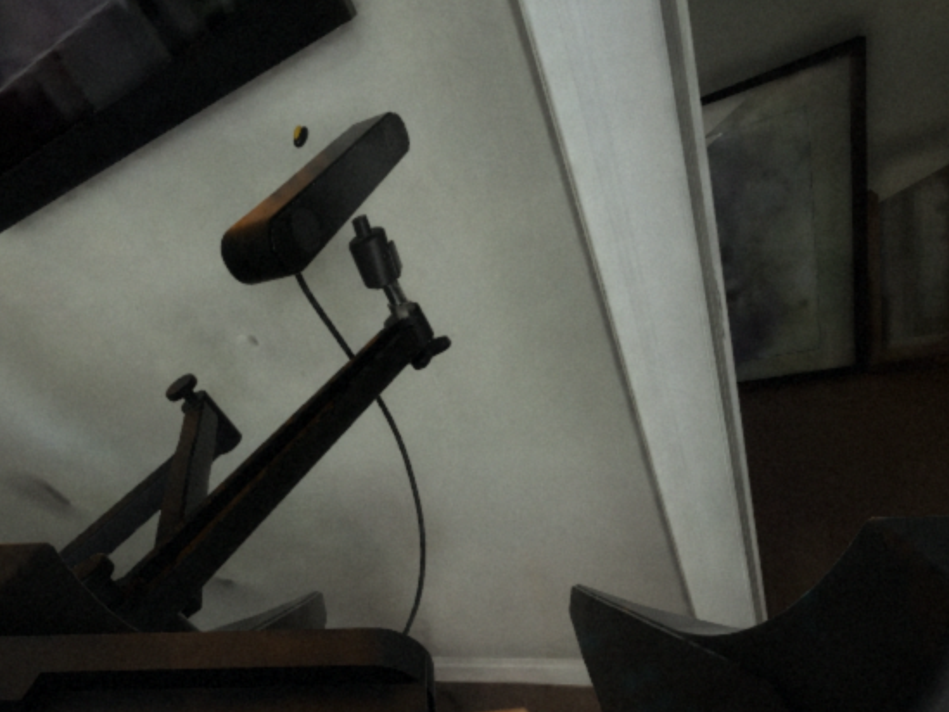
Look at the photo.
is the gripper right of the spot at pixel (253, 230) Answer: yep
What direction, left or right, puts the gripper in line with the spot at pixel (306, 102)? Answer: left
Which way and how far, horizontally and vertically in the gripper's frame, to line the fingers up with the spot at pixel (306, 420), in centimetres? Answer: 7.7 centimetres left and 2.6 centimetres down
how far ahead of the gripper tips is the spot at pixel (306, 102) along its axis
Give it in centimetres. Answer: 38.7 centimetres
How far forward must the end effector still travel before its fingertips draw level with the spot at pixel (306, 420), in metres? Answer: 0.143 metres
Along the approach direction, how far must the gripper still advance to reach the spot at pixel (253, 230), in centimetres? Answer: 12.1 centimetres
